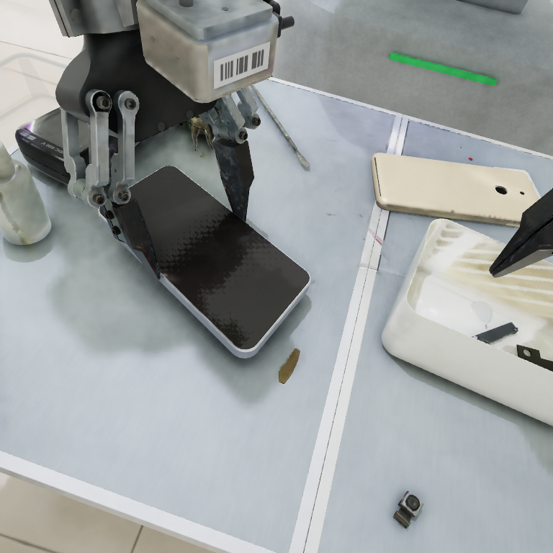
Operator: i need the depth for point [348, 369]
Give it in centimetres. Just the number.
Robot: 26.6
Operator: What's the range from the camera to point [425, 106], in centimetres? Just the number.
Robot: 68.2
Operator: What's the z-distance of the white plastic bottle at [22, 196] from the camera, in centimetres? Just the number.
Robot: 26.4
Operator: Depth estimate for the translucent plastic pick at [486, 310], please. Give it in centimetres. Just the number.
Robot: 30.3
